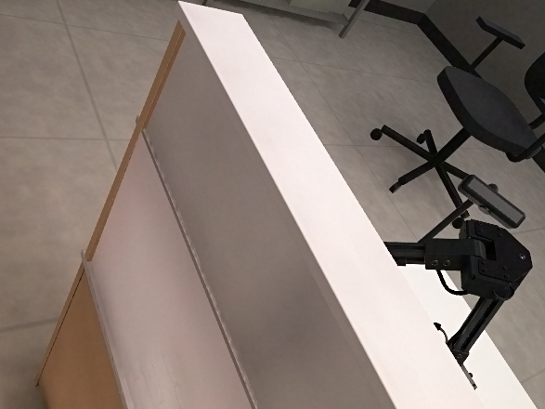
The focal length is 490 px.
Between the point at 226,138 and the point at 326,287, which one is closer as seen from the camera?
the point at 326,287

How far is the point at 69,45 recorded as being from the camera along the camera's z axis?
185.3 centimetres

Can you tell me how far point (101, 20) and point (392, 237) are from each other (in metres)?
1.511

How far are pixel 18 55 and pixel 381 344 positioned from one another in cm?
177.3

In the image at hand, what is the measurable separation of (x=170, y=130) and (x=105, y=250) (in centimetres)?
26.0

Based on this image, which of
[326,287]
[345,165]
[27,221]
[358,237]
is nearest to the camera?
[326,287]

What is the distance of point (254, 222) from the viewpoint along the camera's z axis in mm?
408

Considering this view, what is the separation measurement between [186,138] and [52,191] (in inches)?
42.35

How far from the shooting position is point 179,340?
519 mm

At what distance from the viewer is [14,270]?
48.05 inches

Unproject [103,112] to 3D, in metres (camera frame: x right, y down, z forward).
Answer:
(-0.590, -0.319, 1.715)

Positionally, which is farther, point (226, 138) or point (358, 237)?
point (226, 138)

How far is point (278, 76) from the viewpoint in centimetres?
47.5

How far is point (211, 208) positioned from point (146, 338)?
22.8cm

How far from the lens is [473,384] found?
2.884 feet

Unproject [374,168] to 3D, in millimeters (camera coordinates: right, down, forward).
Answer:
(484, -170, 2352)

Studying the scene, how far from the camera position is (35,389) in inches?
42.42

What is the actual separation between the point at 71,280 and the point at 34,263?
101 mm

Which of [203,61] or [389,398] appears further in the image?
[203,61]

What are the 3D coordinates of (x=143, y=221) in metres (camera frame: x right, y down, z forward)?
(-0.151, 0.020, 0.573)

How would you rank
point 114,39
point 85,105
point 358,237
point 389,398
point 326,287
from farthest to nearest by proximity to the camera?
point 114,39 → point 85,105 → point 358,237 → point 326,287 → point 389,398

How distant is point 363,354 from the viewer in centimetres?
31.3

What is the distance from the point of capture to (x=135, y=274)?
60.8 centimetres
